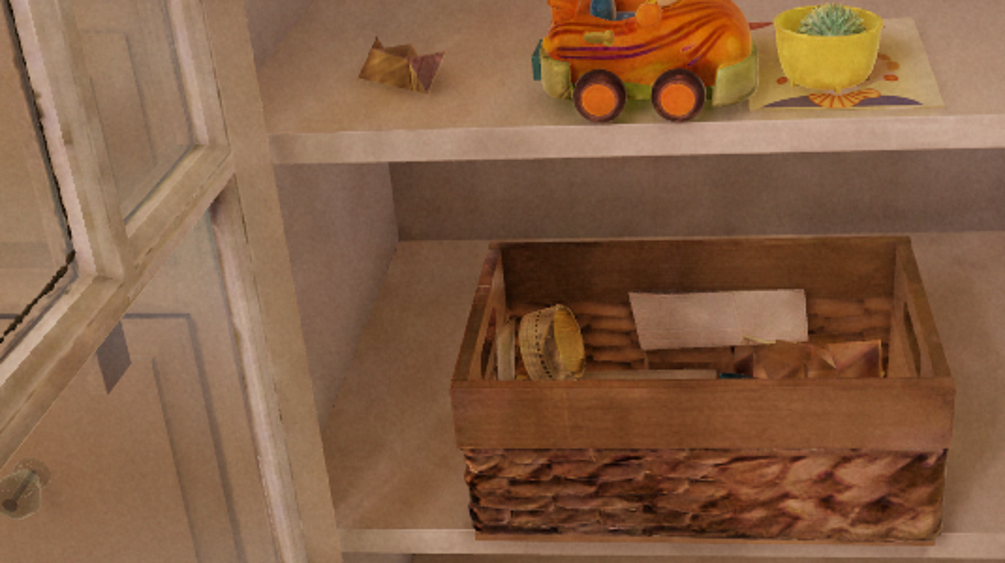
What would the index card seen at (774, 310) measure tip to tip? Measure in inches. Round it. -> roughly 5 in
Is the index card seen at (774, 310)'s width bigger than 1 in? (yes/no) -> yes
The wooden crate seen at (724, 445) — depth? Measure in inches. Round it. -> roughly 31 in
